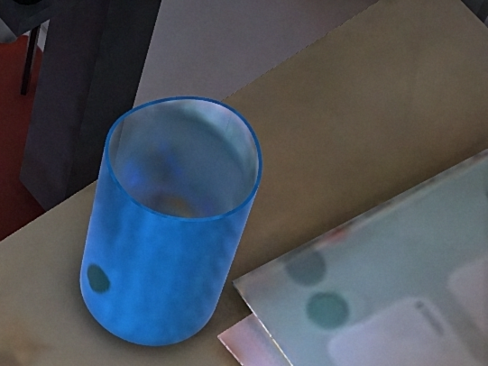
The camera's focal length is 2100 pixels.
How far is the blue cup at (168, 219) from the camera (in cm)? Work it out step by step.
Actual size ≈ 6.6 cm
Endpoints: (92, 204), (241, 235)
Size in the image = sqrt((241 - 92)^2 + (235 - 204)^2) = 152 px
Distance = focal length * actual size / size in the image = 2100 * 6.6 / 152 = 91.2 cm
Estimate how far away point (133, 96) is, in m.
1.252
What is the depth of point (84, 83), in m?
1.207
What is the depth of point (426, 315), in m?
0.992
